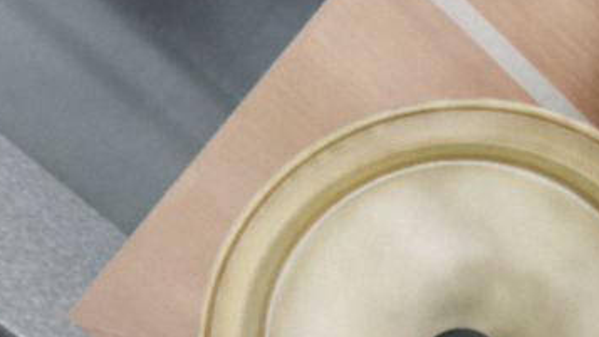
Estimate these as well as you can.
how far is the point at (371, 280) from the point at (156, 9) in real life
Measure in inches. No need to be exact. 41
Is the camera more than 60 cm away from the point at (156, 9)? Yep
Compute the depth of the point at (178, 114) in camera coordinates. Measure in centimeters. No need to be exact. 73
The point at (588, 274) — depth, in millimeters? 117
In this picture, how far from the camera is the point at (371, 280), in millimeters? 135
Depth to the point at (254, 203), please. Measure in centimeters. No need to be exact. 14
